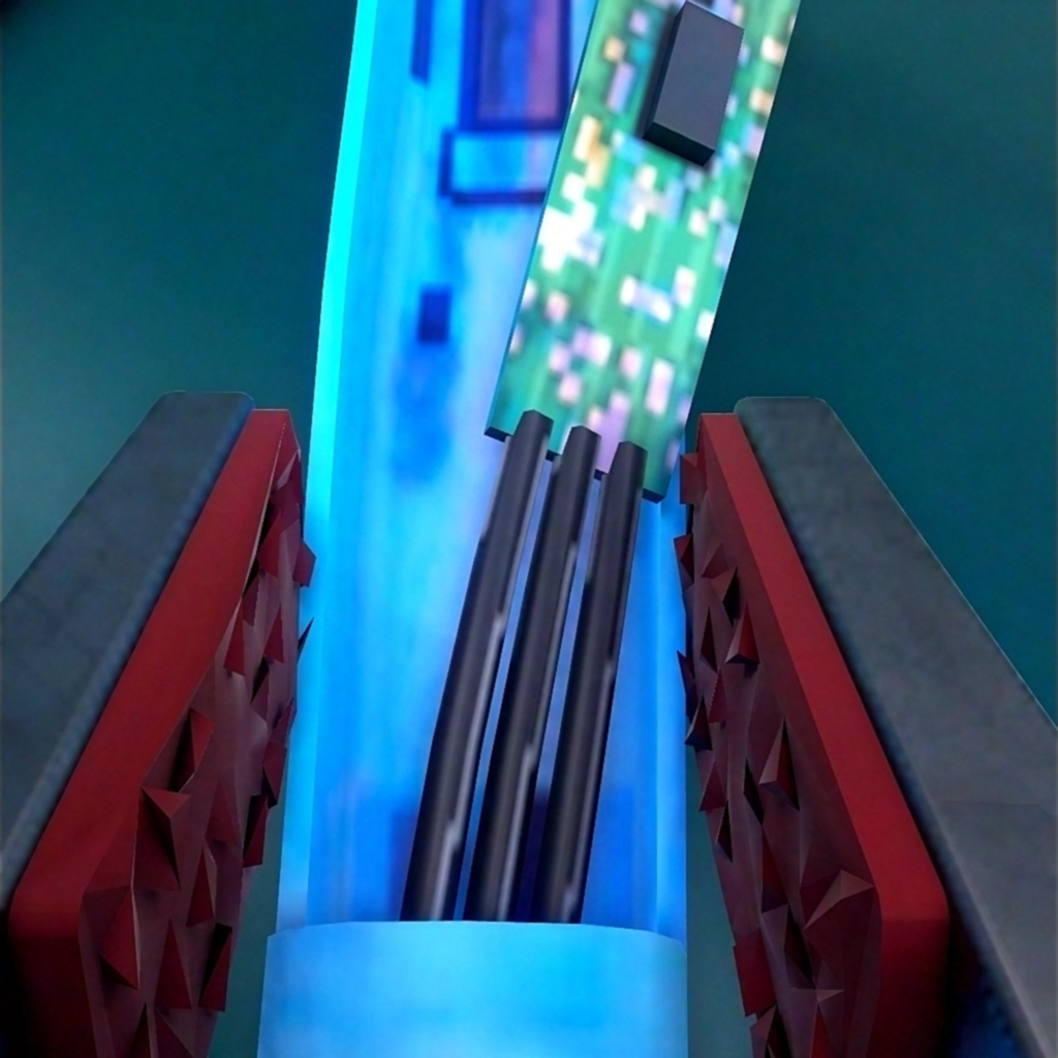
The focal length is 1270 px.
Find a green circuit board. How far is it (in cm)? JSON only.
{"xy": [578, 411], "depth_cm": 7.4}
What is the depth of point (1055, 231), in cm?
14.6
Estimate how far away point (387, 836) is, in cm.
7.5
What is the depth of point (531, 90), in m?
0.10
